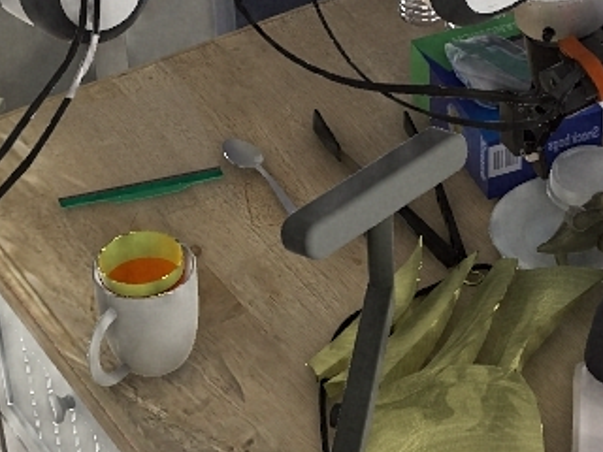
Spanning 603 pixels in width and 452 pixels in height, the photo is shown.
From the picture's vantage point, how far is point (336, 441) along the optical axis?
5.143 ft

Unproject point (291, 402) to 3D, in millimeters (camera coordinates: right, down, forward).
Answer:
(-9, 159, 2051)

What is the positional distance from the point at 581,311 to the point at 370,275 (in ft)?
1.603

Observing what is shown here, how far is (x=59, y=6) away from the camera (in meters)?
1.703

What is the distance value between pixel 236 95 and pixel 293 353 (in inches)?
16.36

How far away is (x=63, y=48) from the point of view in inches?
108.10

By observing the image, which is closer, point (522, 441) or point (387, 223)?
point (387, 223)

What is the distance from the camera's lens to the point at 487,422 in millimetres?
1933

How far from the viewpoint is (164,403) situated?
6.751 feet

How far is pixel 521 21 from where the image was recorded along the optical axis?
205.6cm

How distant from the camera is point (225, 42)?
250.2 centimetres

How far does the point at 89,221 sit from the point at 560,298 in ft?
1.616

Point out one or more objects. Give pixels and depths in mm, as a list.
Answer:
- metal spoon (232,147): 2344 mm
- green cloth (460,407): 1944 mm

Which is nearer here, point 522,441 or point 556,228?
point 522,441

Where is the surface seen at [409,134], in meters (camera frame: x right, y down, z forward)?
(0.111, -0.094, 2.342)

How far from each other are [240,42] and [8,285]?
1.467 ft

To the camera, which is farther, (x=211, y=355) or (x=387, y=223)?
(x=211, y=355)

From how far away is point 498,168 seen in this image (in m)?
2.243
